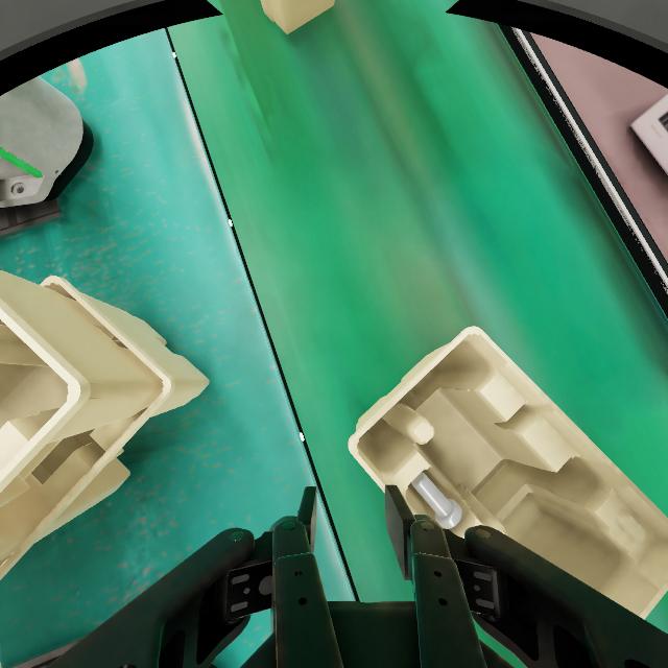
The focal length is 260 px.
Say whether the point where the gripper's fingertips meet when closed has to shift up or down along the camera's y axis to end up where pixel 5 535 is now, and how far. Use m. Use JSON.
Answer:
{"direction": "down", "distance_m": 0.038}

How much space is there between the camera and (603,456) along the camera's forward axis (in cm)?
19.1

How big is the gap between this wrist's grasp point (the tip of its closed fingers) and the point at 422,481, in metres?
0.093

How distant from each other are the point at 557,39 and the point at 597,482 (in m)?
0.316

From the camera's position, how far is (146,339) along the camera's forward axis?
0.809 feet

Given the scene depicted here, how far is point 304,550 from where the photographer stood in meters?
0.085

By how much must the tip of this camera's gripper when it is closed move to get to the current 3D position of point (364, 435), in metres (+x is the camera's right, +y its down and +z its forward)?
(0.023, 0.012, 0.126)

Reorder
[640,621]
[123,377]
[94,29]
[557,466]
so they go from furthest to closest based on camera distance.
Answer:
[557,466]
[123,377]
[640,621]
[94,29]

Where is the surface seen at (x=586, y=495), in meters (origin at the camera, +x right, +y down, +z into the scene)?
(0.207, 0.132, 0.211)

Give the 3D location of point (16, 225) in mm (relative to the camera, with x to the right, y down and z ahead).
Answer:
(-393, -134, 319)

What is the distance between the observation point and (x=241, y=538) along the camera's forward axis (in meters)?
0.092

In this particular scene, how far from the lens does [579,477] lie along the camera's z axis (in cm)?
22.4

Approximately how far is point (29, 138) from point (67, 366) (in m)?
0.335

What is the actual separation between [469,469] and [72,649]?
0.952 ft

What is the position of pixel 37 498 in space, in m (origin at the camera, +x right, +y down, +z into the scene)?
(-0.229, 0.127, 0.198)

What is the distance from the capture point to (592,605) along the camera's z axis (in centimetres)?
6.4

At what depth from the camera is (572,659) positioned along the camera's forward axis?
69 millimetres

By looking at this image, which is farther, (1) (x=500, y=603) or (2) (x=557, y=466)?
(2) (x=557, y=466)

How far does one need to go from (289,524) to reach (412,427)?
13.5 centimetres

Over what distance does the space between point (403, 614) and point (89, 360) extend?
19.4 cm

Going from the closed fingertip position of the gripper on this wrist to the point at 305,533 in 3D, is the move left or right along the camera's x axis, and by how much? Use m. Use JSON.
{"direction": "left", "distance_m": 0.020}

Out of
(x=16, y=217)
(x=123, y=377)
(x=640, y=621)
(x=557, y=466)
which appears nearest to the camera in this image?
(x=640, y=621)

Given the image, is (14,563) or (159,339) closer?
(14,563)

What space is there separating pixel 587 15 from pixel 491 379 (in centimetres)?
24.3

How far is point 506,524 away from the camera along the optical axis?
26.7 centimetres

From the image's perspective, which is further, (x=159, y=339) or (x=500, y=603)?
(x=159, y=339)

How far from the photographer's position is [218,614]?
0.084 meters
